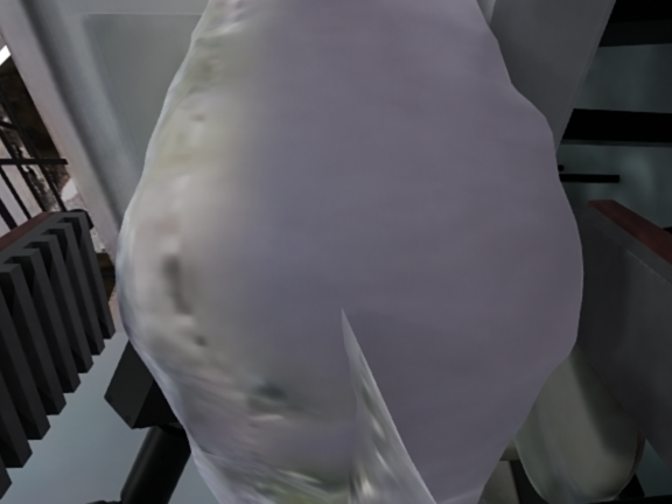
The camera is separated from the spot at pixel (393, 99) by 6.6 centimetres.
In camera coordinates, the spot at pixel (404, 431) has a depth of 6.3 centimetres.
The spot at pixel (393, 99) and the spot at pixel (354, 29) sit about 2.0 centimetres from each other.
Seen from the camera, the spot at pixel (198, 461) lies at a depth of 9.3 centimetres.
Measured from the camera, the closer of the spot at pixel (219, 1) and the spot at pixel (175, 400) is the spot at pixel (175, 400).
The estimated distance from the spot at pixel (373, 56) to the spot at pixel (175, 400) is 5.8 centimetres.
